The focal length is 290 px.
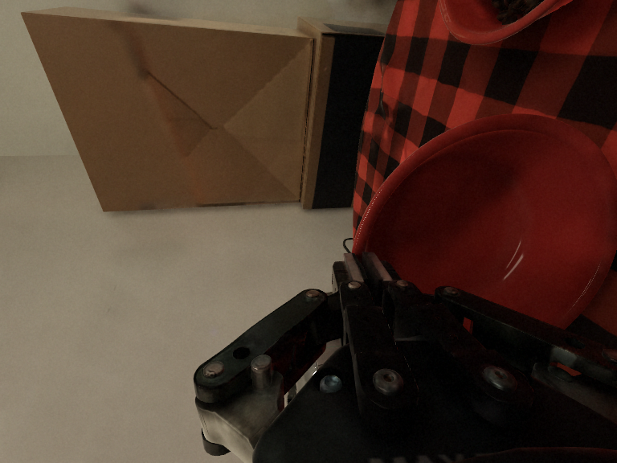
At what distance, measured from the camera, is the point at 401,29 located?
0.416 meters

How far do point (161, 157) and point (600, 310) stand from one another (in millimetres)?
982

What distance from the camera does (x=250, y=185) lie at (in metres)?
1.017

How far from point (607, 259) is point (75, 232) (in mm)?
1159

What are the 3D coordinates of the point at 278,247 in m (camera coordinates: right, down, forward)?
(-0.097, 0.053, 0.951)

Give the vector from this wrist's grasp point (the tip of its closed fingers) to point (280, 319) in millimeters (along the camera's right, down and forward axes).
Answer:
(-38, 9, -68)

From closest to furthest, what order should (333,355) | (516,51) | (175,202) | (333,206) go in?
(333,355) < (516,51) < (175,202) < (333,206)

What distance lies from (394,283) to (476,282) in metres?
0.144

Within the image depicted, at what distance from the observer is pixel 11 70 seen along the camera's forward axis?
3.195ft

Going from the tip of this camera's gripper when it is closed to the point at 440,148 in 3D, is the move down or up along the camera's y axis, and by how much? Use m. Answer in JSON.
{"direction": "up", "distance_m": 0.063}

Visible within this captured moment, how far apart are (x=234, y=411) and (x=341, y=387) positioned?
0.028 meters

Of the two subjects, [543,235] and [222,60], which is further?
[222,60]

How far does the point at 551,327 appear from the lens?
96mm

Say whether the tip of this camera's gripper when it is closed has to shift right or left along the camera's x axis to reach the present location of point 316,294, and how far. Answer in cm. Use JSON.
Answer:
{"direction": "left", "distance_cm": 2.5}

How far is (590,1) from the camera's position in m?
0.200

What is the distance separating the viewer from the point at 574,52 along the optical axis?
0.212m

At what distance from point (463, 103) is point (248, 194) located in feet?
2.682

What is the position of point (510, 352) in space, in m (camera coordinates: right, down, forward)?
(0.068, 0.041, 0.099)

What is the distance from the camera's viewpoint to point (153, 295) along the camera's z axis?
781 millimetres

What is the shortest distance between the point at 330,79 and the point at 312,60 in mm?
68

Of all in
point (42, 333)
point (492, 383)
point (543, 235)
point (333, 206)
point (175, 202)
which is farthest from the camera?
point (333, 206)

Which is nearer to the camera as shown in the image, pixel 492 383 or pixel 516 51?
pixel 492 383

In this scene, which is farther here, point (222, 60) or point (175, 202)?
point (175, 202)

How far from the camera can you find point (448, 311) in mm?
97

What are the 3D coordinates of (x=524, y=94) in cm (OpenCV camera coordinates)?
(18.3, -11.6, 24.9)

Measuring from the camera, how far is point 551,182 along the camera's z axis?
0.614 ft

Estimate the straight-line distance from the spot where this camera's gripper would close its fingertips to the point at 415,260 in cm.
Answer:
7.5
